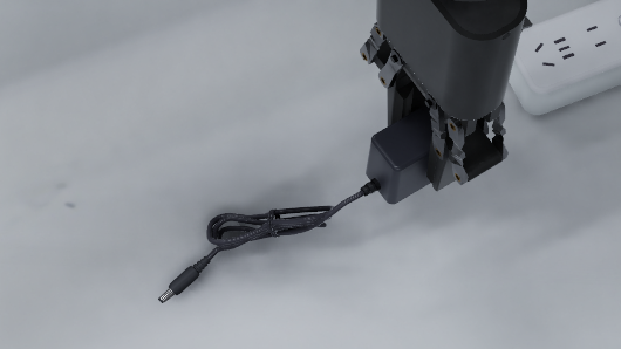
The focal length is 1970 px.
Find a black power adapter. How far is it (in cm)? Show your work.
Location: (401, 150)
Edges: (369, 152), (428, 155)
Size in pixels = √((428 - 369)² + (155 - 152)²) = 59 px
True size ≈ 3.8 cm
Depth = focal length × true size / size in pixels = 1970 × 3.8 / 59 = 126.9 cm
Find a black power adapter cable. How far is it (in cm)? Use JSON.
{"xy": [275, 226], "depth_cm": 124.8}
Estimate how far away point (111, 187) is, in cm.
129.1
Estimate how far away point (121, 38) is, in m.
1.337
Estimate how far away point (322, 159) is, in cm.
130.4
